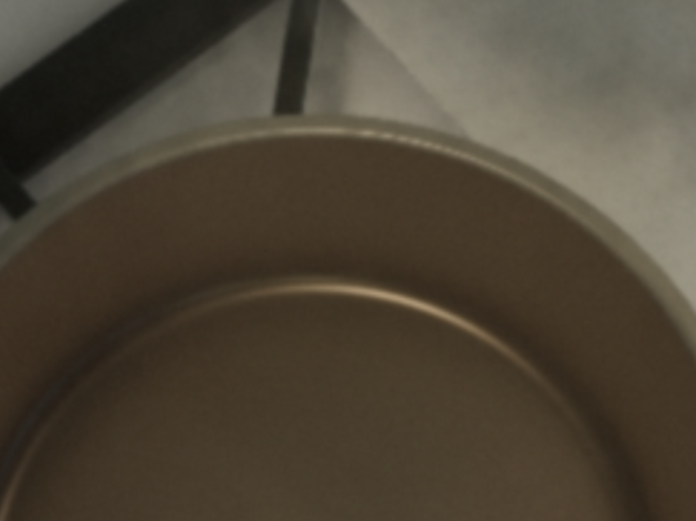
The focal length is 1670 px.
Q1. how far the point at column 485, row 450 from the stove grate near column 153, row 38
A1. About 14.3 cm

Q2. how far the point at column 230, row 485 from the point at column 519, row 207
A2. About 8.4 cm

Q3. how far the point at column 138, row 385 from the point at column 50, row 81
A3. About 9.6 cm

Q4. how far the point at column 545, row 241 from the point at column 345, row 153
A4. About 4.3 cm

